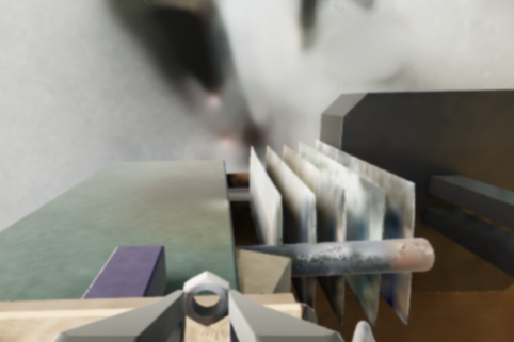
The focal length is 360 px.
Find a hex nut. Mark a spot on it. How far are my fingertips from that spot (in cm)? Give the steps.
Where the fingertips would meet: at (207, 304), depth ≈ 15.1 cm
Hex nut: at (215, 285), depth ≈ 14.3 cm
Forward = object depth - fingertip depth = 14.3 - 15.1 = -0.8 cm
Right of the fingertips ≈ 0.4 cm
Down from the fingertips ≈ -1.0 cm
Distance = sqrt(forward^2 + right^2 + down^2) = sqrt((-0.8)^2 + 0.4^2 + (-1.0)^2) = 1.3 cm
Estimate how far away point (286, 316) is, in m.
0.09
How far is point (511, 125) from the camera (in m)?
0.98
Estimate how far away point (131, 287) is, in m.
0.29
